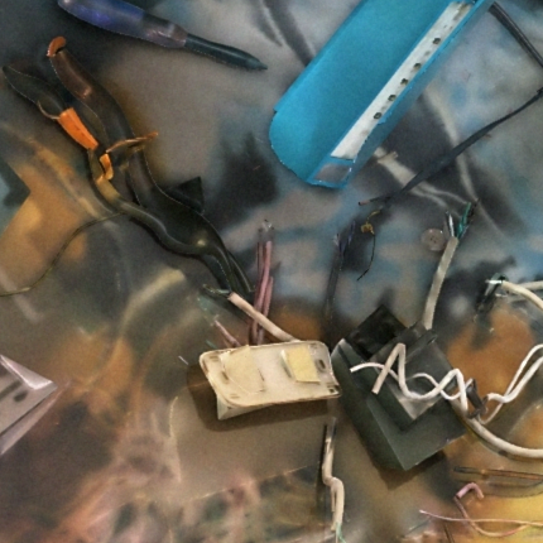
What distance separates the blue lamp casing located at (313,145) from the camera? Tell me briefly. 2.47 m from the camera.
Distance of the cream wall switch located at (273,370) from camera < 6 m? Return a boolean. True
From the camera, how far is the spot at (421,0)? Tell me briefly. Its depth is about 2.55 m.
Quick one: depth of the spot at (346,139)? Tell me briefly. 2.48 m.
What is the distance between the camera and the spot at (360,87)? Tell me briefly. I'd estimate 2.50 m.
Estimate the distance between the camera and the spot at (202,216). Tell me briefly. It's roughly 2.41 m from the lens.
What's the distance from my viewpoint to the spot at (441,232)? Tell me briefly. 2.48 m, roughly.
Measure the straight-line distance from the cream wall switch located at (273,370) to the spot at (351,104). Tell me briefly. Straight line: 0.24 m.
